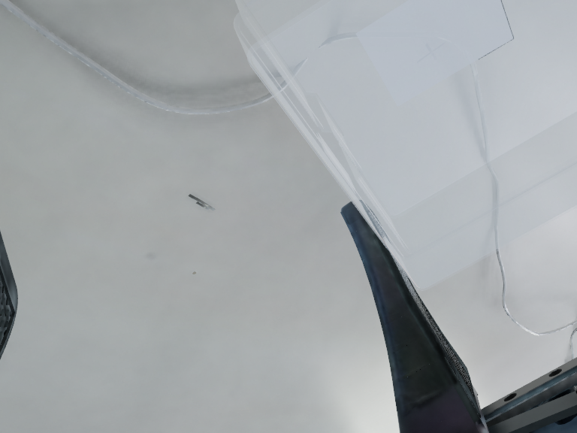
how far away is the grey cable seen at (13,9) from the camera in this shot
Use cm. I'd say 17.7 centimeters.
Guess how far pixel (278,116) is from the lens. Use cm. 24.7 centimeters from the camera.
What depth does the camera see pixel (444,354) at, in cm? About 18.2 centimeters from the camera.
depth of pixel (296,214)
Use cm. It's roughly 29.4 centimeters from the lens.
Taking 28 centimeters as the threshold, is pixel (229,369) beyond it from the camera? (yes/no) Yes.
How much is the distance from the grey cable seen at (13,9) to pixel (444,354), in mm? Estimated: 148 millimeters.
